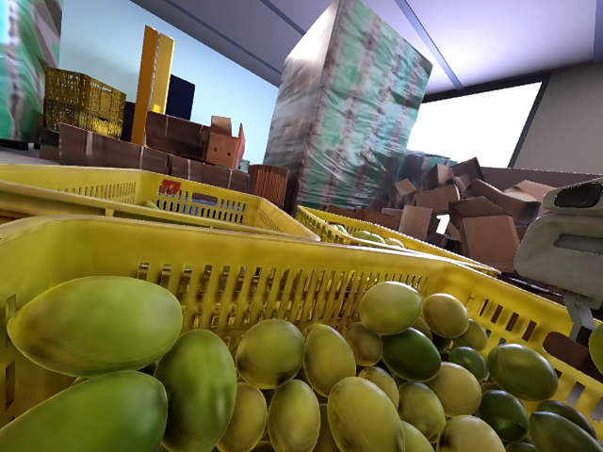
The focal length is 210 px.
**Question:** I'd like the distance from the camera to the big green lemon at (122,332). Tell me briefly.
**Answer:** I'd estimate 113 millimetres.

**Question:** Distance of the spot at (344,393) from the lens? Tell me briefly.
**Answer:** Depth: 162 millimetres.

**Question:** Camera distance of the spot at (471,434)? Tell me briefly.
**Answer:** The camera is 164 millimetres from the spot at (471,434).

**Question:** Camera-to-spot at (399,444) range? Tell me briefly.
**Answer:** Its depth is about 138 millimetres.

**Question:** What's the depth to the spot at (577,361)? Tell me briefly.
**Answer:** I'd say 590 millimetres.

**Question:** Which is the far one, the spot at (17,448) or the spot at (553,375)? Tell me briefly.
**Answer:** It would be the spot at (553,375).

